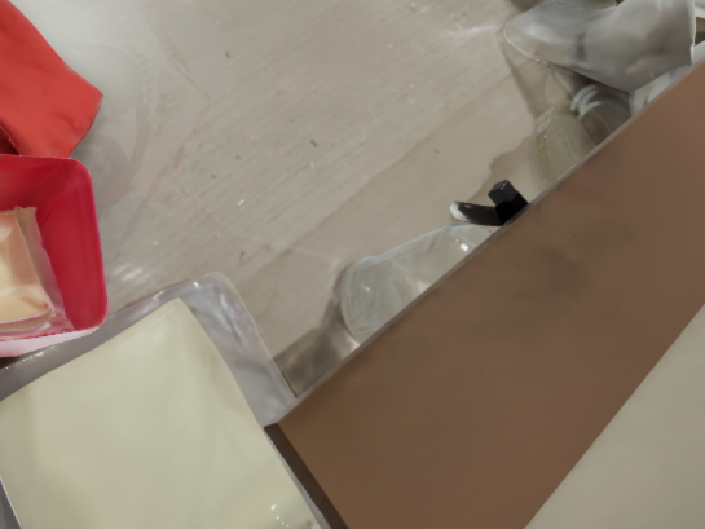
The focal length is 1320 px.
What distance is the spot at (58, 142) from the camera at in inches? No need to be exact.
Depth: 37 inches.
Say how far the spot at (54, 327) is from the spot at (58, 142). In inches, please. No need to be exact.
My estimate is 6 inches.
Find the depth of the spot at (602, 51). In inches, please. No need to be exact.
The depth is 53 inches.
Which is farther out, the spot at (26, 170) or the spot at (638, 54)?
It's the spot at (638, 54).
